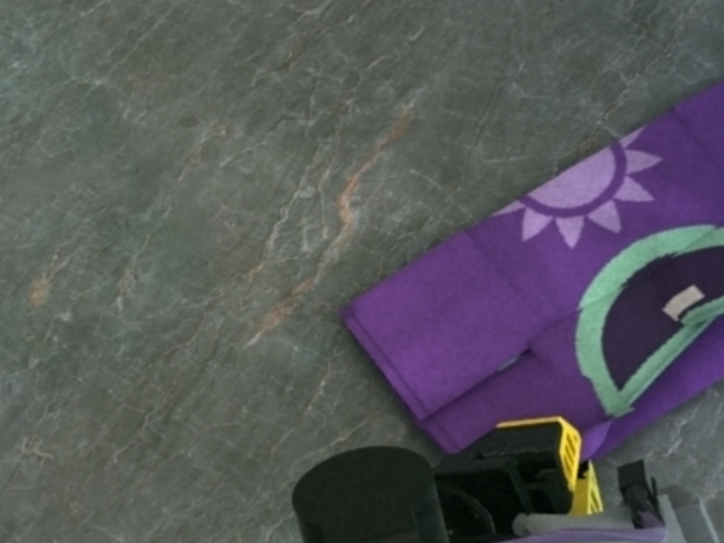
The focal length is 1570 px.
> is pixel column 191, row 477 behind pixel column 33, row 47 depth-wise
No
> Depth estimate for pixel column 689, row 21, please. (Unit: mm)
949 millimetres
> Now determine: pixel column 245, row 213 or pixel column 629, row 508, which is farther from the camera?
Pixel column 245, row 213
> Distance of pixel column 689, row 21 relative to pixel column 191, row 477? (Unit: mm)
398 millimetres
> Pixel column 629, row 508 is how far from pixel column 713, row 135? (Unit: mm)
304 millimetres
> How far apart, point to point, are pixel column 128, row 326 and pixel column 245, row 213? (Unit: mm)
97 millimetres
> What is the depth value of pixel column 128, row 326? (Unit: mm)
898 millimetres
